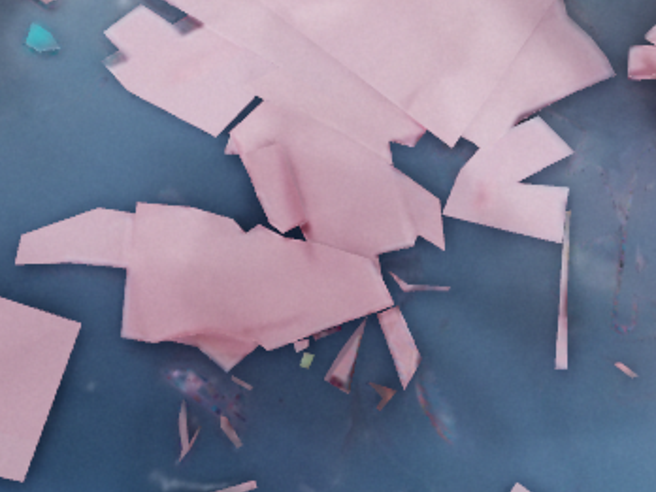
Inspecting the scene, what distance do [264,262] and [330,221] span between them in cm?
4.6

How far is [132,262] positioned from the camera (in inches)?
18.50

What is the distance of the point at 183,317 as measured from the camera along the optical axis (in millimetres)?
461

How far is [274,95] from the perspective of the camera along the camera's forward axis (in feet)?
1.77

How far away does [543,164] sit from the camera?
1.830ft

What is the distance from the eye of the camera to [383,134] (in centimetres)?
54.3

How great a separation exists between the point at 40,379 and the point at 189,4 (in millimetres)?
231

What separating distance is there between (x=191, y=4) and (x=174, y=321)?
197mm

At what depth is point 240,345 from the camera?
0.47 m

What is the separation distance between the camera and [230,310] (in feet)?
1.53

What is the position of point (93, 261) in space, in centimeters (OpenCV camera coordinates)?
(-11.0, 0.7, 46.9)

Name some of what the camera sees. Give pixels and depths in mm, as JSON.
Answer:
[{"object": "cut pink paper sheet", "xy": [530, 83], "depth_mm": 584}]

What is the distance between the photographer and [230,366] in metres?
0.46

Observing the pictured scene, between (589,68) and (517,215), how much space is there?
13.0cm

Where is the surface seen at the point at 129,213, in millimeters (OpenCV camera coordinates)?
(-97, -16, 485)
